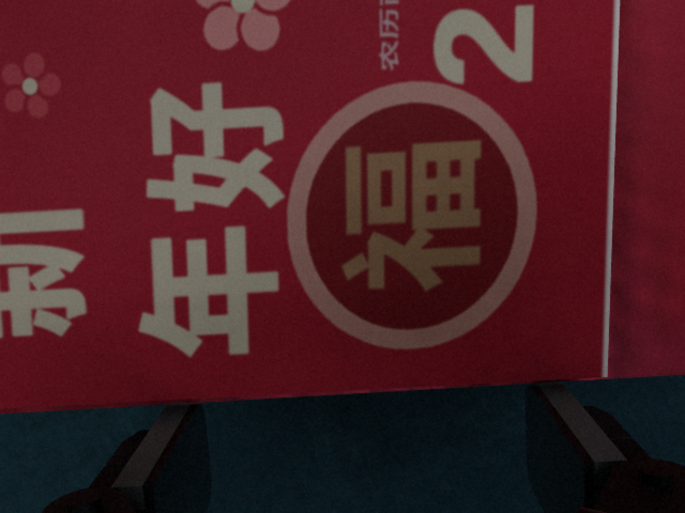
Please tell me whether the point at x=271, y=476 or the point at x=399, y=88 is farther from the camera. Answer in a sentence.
Depth comparison of the point at x=271, y=476 and the point at x=399, y=88: the farther is the point at x=271, y=476.

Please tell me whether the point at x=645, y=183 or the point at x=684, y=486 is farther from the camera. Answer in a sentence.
Depth comparison of the point at x=645, y=183 and the point at x=684, y=486: the farther is the point at x=645, y=183.

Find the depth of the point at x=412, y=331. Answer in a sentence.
The point at x=412, y=331 appears at a camera distance of 5 inches.

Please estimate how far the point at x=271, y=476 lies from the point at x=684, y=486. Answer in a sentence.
The real-world distance between the point at x=271, y=476 and the point at x=684, y=486 is approximately 6 inches.

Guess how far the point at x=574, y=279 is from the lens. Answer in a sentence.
By my estimate, the point at x=574, y=279 is 5 inches from the camera.

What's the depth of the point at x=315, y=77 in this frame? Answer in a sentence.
Measured from the camera, the point at x=315, y=77 is 5 inches away.

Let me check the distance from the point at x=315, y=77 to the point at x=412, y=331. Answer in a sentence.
The direct distance between the point at x=315, y=77 and the point at x=412, y=331 works out to 2 inches.

